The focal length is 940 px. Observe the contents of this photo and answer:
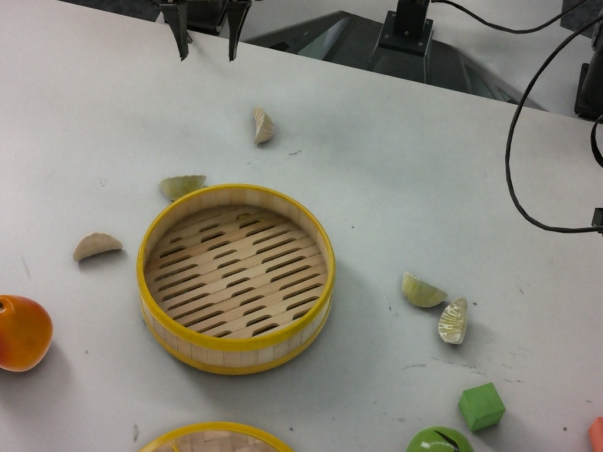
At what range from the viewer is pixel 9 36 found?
4.361 ft

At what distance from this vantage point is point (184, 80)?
129.7cm

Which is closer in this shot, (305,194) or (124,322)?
(124,322)

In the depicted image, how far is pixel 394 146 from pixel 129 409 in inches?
19.46

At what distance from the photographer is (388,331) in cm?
107.5

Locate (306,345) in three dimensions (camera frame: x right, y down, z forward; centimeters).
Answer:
(0.6, 13.3, 104.9)

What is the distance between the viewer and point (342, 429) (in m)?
1.000

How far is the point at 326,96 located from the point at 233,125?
13.9 centimetres

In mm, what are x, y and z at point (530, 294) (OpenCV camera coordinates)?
(272, 81, 1117)

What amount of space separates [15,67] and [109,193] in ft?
0.869

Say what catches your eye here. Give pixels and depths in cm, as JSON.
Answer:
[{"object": "bamboo steamer", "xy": [237, 346], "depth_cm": 98.3}, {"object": "yellow green dumpling", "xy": [457, 315], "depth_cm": 106.8}, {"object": "white dumpling", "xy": [98, 246], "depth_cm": 110.6}, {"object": "green cube", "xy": [479, 411], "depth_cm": 98.5}]

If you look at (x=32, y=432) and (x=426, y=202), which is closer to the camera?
(x=32, y=432)

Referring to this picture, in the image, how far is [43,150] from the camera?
3.959 ft

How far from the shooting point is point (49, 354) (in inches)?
40.68

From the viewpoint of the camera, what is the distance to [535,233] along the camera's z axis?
46.13 inches

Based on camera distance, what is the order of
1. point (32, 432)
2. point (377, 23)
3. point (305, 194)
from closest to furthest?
1. point (32, 432)
2. point (305, 194)
3. point (377, 23)

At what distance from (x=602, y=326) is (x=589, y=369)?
0.062 m

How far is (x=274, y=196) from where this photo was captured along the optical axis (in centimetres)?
110.9
